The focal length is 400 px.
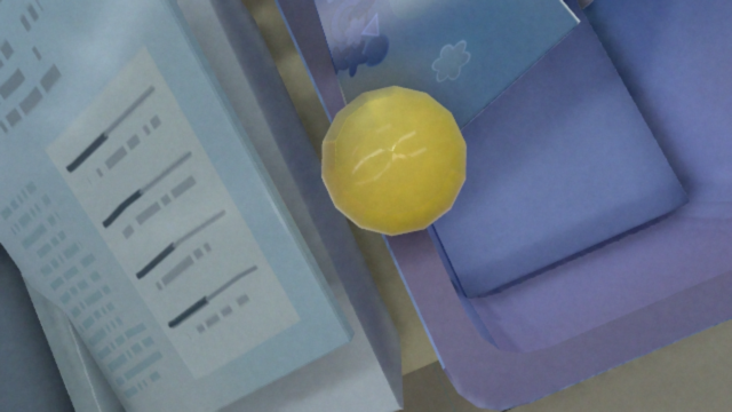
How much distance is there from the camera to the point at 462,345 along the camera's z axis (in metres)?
0.128

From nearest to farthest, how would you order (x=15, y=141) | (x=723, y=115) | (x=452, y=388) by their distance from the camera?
(x=15, y=141) → (x=723, y=115) → (x=452, y=388)

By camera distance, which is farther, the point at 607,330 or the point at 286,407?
the point at 286,407

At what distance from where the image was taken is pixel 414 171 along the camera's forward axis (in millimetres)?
95

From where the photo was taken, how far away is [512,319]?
155mm

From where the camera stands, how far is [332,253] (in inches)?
6.31

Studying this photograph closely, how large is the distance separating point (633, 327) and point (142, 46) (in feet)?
0.522

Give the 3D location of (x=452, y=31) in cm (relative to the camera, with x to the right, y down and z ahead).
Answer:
(2.7, -5.6, 12.8)

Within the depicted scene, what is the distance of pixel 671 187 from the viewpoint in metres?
0.181

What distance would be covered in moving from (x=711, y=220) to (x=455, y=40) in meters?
0.128

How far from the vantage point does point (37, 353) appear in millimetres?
149

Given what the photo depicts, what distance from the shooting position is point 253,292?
0.117 meters

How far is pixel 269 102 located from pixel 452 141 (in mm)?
102

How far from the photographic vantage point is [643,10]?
161mm

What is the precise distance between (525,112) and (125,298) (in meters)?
0.178

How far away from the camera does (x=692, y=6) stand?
0.462 ft

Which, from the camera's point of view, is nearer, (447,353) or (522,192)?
(447,353)

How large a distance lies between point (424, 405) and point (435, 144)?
1.071m

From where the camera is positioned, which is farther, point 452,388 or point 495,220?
point 452,388

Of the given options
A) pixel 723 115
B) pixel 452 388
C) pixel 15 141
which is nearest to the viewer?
pixel 15 141

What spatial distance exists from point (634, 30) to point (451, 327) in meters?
0.147

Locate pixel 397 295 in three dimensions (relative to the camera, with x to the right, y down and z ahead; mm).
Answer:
(19, 55, 249)

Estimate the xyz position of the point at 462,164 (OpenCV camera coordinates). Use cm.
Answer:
(2.5, -1.1, 10.4)
